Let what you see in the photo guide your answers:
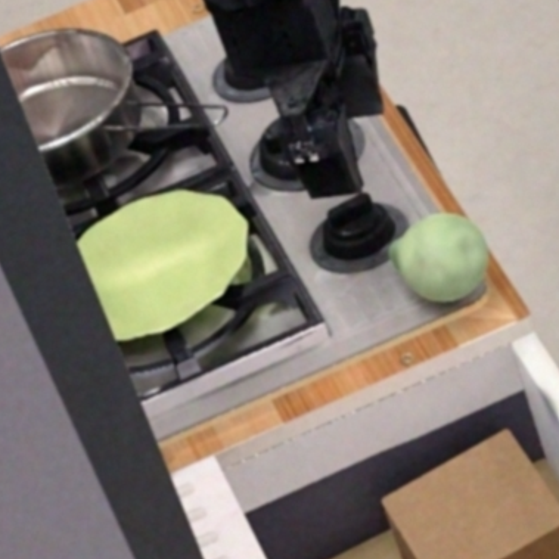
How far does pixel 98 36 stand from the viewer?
177.8cm

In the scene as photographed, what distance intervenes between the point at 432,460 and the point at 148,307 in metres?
0.152

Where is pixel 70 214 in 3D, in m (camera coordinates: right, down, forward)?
(-0.103, -0.032, 1.739)

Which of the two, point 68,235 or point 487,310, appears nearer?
point 68,235

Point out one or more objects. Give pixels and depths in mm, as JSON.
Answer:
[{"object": "cardboard block", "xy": [500, 552], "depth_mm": 1589}, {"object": "green pear", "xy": [428, 250], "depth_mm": 1604}, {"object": "knob", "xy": [347, 229], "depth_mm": 1668}, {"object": "yellow green plate", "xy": [164, 255], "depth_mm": 1678}]

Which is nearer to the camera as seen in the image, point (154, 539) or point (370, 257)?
point (154, 539)

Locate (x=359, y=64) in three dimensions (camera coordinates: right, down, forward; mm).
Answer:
(37, -99, 1617)

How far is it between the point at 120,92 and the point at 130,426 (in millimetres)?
598

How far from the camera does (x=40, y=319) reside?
3.673ft

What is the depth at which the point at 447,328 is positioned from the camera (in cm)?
163.6

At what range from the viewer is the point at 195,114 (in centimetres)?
177.6

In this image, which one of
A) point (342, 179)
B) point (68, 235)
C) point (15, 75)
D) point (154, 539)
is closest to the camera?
point (68, 235)

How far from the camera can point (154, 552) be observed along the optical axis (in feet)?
3.901

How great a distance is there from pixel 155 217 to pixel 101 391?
1.816 feet

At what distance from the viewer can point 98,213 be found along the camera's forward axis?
5.683ft

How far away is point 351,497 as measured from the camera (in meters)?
1.656

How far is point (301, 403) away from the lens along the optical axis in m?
1.624

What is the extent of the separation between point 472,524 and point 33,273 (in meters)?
0.536
